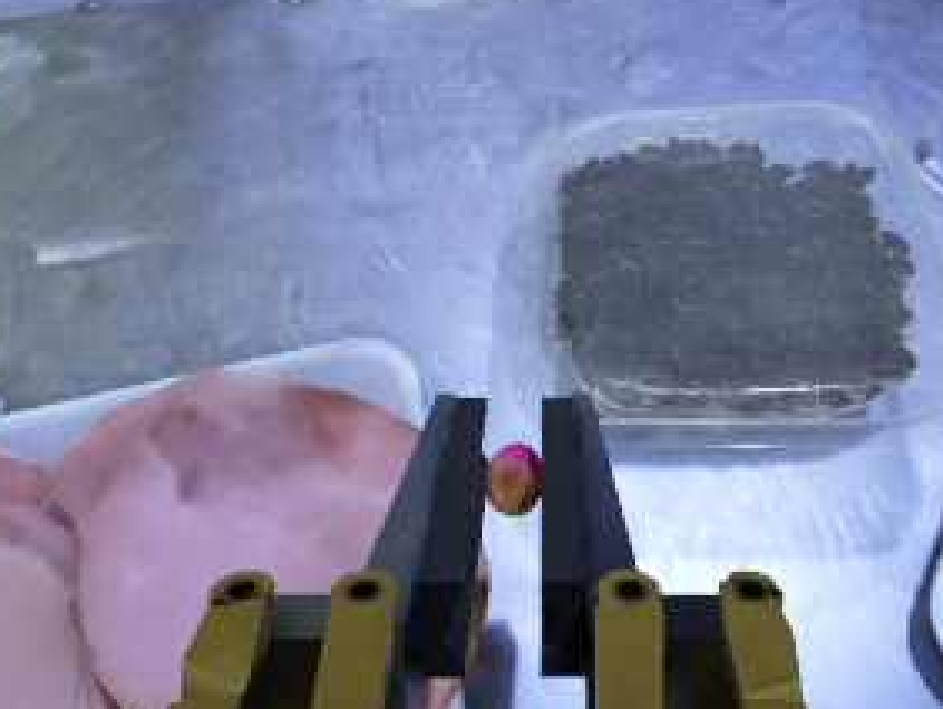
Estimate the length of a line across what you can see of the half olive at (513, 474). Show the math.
Actual size ~ 1.7 cm
Edge pixels: (513, 444), (513, 517)
Apparent size = 517 - 444 = 73 px
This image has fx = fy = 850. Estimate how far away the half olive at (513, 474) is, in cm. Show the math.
Depth = focal length * actual size / apparent size = 850 * 1.7 / 73 = 19.8 cm
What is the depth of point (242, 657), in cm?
11.7
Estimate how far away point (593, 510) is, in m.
0.157
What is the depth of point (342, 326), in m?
0.330
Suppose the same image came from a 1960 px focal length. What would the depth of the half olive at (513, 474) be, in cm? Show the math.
Depth = focal length * actual size / apparent size = 1960 * 1.7 / 73 = 45.6 cm
